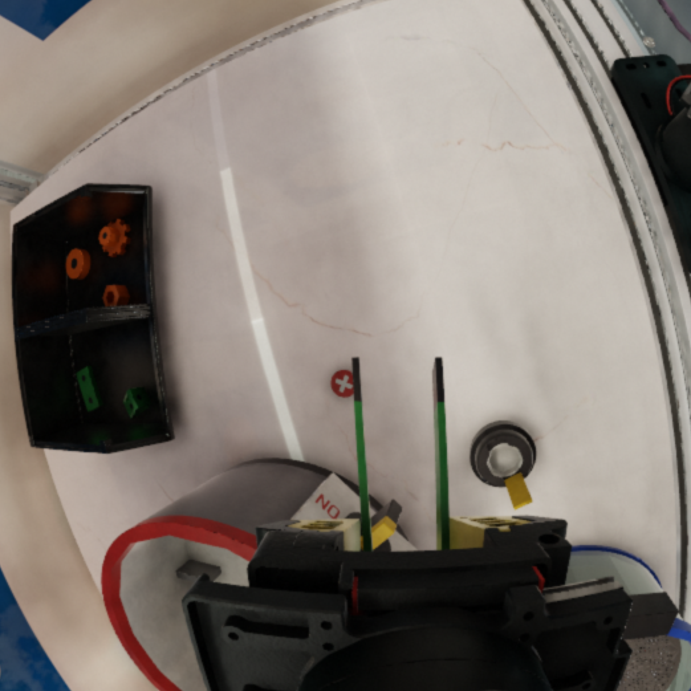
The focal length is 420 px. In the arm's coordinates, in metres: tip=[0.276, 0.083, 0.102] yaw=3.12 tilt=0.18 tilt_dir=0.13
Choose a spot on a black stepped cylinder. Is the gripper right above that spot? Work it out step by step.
Black stepped cylinder: at (509, 455)
Going straight down, the gripper lands at: (430, 433)
Error right in the picture ≈ 0.063 m
Error up in the picture ≈ -0.014 m
Picture right, in the arm's axes = (cos(yaw), sin(yaw)) = (cos(3.12), sin(3.12)) = (-1.000, 0.022)
Picture up, in the arm's axes = (-sin(yaw), cos(yaw)) = (-0.022, -1.000)
Move = error right × picture right + error up × picture up = 0.063 × (-1.000, 0.022) + (-0.014) × (-0.022, -1.000) = (-0.063, 0.015) m
Goal = tip + move = (0.276, 0.083) + (-0.063, 0.015) = (0.213, 0.098) m
Length of the move = √((-0.063)² + 0.015²) = 0.065 m
Lined up (within 0.02 m)? 0.065 ≥ 0.02, so no
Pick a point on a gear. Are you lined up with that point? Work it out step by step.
Gear: at (116, 235)
Going straight down, the gripper lands at: (430, 433)
Error right in the picture ≈ -0.310 m
Error up in the picture ≈ 0.178 m
Picture right, in the arm's axes = (cos(yaw), sin(yaw)) = (cos(3.12), sin(3.12)) = (-1.000, 0.022)
Picture up, in the arm's axes = (-sin(yaw), cos(yaw)) = (-0.022, -1.000)
Move = error right × picture right + error up × picture up = -0.310 × (-1.000, 0.022) + 0.178 × (-0.022, -1.000) = (0.306, -0.185) m
Goal = tip + move = (0.276, 0.083) + (0.306, -0.185) = (0.582, -0.102) m
Length of the move = √(0.306² + (-0.185)²) = 0.358 m
Lined up (within 0.02 m)? 0.358 ≥ 0.02, so no
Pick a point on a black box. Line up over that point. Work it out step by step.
Black box: at (57, 350)
Going straight down, the gripper lands at: (430, 433)
Error right in the picture ≈ -0.404 m
Error up in the picture ≈ 0.059 m
Picture right, in the arm's axes = (cos(yaw), sin(yaw)) = (cos(3.12), sin(3.12)) = (-1.000, 0.022)
Picture up, in the arm's axes = (-sin(yaw), cos(yaw)) = (-0.022, -1.000)
Move = error right × picture right + error up × picture up = -0.404 × (-1.000, 0.022) + 0.059 × (-0.022, -1.000) = (0.403, -0.068) m
Goal = tip + move = (0.276, 0.083) + (0.403, -0.068) = (0.679, 0.015) m
Length of the move = √(0.403² + (-0.068)²) = 0.409 m
Already lined up (within 0.02 m)? 0.409 ≥ 0.02, so no
